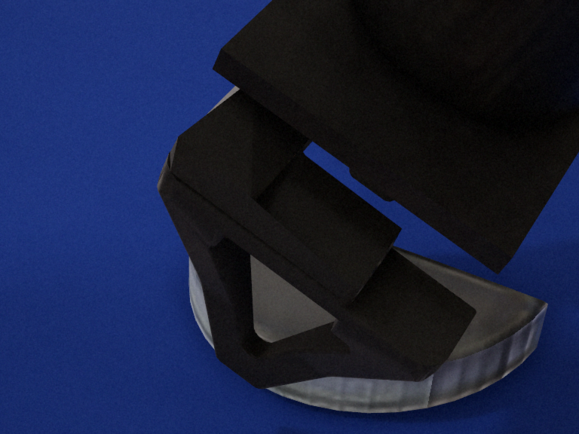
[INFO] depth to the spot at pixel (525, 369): 34 cm
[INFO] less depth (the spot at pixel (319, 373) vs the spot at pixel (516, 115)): the spot at pixel (516, 115)
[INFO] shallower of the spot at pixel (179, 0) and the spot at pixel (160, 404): the spot at pixel (160, 404)
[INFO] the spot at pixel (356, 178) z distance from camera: 36 cm
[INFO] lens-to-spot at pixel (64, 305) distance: 36 cm
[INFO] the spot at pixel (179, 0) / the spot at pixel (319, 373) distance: 25 cm
